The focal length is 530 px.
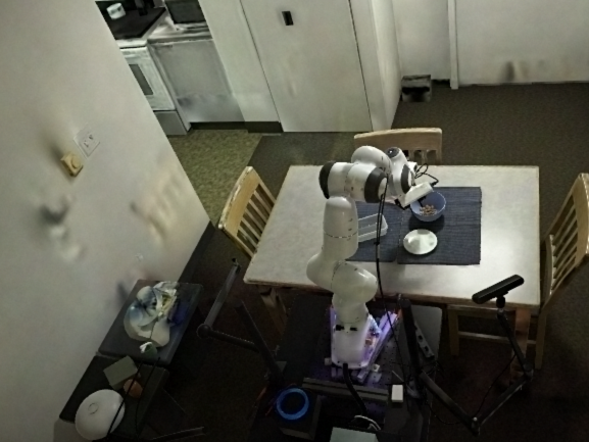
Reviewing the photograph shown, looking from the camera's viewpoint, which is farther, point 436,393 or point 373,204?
point 373,204

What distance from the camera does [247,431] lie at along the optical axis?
2.669 m

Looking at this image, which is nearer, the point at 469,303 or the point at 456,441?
the point at 469,303

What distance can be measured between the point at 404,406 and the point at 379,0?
2673 millimetres

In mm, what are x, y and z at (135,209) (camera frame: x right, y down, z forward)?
(-875, -61, 2939)

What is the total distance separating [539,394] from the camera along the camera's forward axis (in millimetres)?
2437

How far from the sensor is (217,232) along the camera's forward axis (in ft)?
12.191

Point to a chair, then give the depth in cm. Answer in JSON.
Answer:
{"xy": [586, 227], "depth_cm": 195.4}

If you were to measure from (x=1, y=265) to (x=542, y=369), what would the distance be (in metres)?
2.458

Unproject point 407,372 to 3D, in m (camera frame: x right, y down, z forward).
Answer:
(0.406, 0.541, 1.896)

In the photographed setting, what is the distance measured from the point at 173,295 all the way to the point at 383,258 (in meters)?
1.097

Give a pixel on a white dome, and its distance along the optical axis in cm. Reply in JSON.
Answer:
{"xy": [94, 418], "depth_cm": 233.9}

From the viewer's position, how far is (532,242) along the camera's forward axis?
2.114 metres

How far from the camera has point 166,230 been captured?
126.64 inches

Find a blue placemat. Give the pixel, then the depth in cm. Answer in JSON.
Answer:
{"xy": [451, 235], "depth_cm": 223.5}

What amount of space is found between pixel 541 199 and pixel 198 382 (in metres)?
2.286

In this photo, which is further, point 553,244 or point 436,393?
point 553,244

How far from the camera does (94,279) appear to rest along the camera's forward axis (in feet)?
8.799

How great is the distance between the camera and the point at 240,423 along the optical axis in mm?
2709

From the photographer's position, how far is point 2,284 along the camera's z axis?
2201mm
